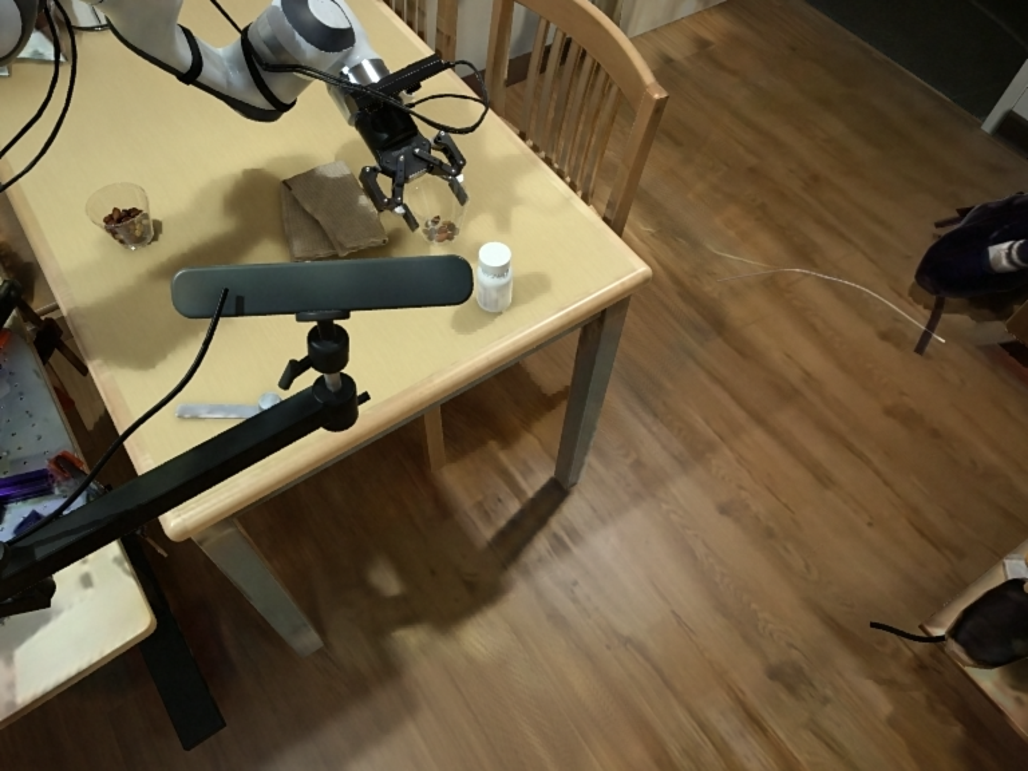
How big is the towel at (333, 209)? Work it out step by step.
Real size ≈ 13.3 cm
Edge pixels: (283, 224), (368, 200)
Apparent size = sqrt((368 - 283)^2 + (224 - 200)^2) = 88 px
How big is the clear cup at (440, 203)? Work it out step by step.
Real size ≈ 9.4 cm
Edge pixels: (428, 176), (457, 238)
Apparent size = sqrt((457 - 428)^2 + (238 - 176)^2) = 68 px
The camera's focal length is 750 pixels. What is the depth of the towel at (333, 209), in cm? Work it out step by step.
Depth = focal length * real size / apparent size = 750 * 13.3 / 88 = 113.4 cm
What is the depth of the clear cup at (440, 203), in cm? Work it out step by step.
Depth = focal length * real size / apparent size = 750 * 9.4 / 68 = 103.7 cm
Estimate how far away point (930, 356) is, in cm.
202.4
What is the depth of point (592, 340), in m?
1.28
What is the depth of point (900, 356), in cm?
202.1
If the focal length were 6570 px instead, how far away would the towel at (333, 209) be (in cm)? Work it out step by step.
Depth = focal length * real size / apparent size = 6570 * 13.3 / 88 = 993.0 cm
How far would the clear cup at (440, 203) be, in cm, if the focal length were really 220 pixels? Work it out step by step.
Depth = focal length * real size / apparent size = 220 * 9.4 / 68 = 30.4 cm
